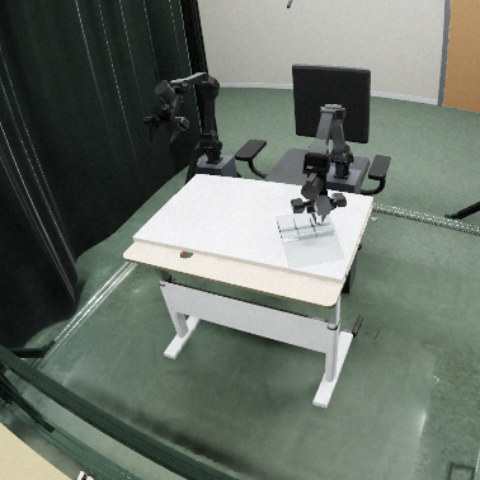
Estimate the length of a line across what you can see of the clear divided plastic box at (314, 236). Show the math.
Real size ≈ 18.3 cm
Opposite edges: (283, 244), (336, 231)
Apparent size = √((336 − 283)² + (244 − 231)²) = 55 px
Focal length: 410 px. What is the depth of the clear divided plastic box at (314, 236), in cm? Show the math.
Depth = focal length × real size / apparent size = 410 × 18.3 / 55 = 136.4 cm
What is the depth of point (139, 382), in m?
1.77
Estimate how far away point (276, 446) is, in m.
1.50
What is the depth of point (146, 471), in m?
1.46
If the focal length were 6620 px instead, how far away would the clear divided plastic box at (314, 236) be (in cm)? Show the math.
Depth = focal length × real size / apparent size = 6620 × 18.3 / 55 = 2202.7 cm
